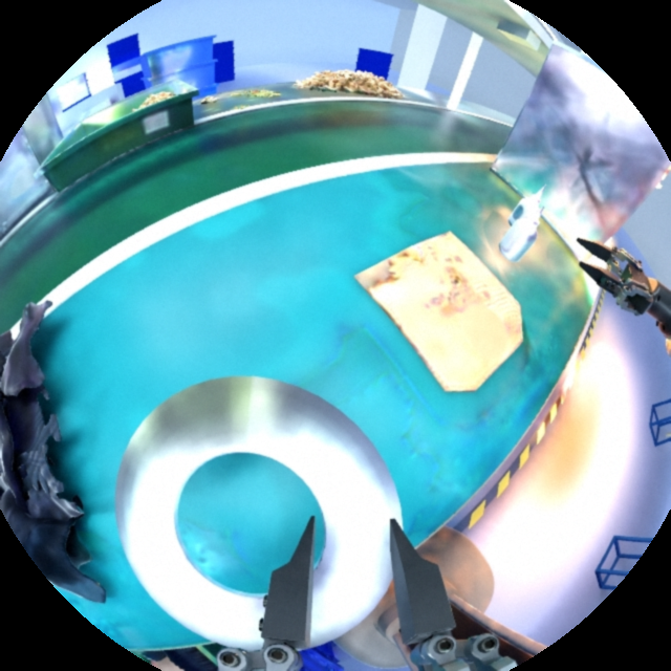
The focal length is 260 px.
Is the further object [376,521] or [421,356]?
[421,356]

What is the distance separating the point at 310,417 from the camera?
10.8 centimetres

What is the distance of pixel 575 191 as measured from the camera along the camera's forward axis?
297mm

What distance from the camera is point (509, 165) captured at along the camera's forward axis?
398 millimetres

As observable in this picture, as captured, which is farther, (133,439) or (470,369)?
(470,369)

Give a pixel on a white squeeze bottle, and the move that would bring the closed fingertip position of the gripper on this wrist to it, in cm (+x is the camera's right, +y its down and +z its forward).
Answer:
[521, 234], offset (23.7, -21.3, 16.7)

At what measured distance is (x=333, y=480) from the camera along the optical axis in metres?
0.096

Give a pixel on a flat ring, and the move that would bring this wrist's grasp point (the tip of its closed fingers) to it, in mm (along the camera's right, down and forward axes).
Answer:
(210, 414), offset (-62, -46, 6)

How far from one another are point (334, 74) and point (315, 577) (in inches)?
44.46

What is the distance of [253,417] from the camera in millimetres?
104

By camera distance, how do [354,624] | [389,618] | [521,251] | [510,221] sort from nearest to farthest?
1. [354,624]
2. [521,251]
3. [510,221]
4. [389,618]

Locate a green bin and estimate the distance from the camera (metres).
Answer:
(173,116), 0.361 metres

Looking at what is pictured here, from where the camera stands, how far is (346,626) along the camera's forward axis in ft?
0.198

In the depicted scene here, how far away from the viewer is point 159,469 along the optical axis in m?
0.085

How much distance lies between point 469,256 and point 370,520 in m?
0.306

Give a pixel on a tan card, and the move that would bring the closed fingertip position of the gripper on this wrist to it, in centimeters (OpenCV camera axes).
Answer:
(439, 296), offset (10.0, -12.1, 15.5)

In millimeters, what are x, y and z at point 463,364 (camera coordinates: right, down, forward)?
(119, 27, 221)

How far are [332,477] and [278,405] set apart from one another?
0.128 ft

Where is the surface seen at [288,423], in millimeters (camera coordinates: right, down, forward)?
(-20, 37, 105)

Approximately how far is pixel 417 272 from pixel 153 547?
0.302m

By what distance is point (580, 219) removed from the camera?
0.316m
